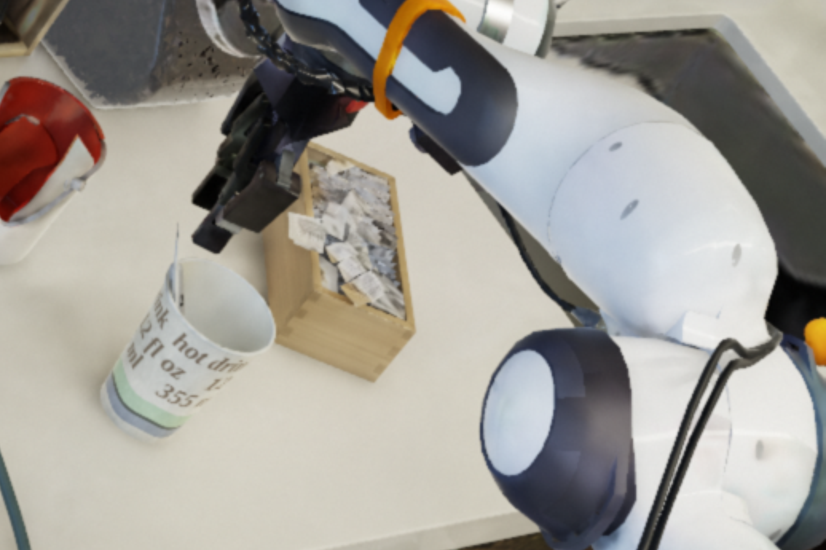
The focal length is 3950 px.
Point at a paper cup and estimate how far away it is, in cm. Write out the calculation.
Position in the image: (214, 321)
Endpoints: (105, 411), (248, 282)
Size in the image = sqrt((248 - 105)^2 + (411 - 282)^2) = 193 px
Real size ≈ 13.4 cm
Depth = focal length * real size / size in the image = 3950 * 13.4 / 193 = 274.2 cm
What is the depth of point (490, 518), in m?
2.938
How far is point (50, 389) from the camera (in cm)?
274.6
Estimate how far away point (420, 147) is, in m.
2.574
